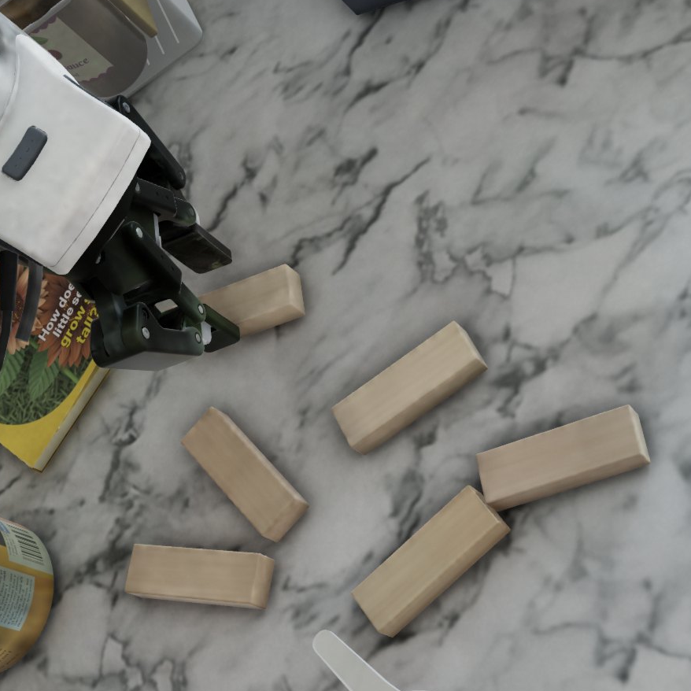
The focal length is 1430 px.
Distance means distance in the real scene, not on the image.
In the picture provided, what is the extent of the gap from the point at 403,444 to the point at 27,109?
0.249 metres

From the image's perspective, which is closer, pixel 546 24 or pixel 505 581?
pixel 505 581

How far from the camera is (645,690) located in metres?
0.597

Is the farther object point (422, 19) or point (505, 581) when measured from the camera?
point (422, 19)

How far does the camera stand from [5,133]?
1.780 ft

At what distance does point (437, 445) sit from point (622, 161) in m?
0.164

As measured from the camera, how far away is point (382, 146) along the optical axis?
0.759 m

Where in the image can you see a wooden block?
[603, 432]

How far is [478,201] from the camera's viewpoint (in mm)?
720

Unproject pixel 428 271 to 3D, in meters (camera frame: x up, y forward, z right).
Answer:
(0.037, 0.719, 0.042)

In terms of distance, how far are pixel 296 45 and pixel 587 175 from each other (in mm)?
204

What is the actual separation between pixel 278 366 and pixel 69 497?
0.138m

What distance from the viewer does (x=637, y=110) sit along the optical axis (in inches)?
27.39

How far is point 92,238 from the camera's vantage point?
0.542 m

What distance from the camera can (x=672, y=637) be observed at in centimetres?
59.9

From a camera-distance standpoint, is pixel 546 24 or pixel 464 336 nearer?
pixel 464 336

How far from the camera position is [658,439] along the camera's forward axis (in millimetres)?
633

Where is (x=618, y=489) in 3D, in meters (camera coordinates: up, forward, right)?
(-0.065, 0.633, 0.122)
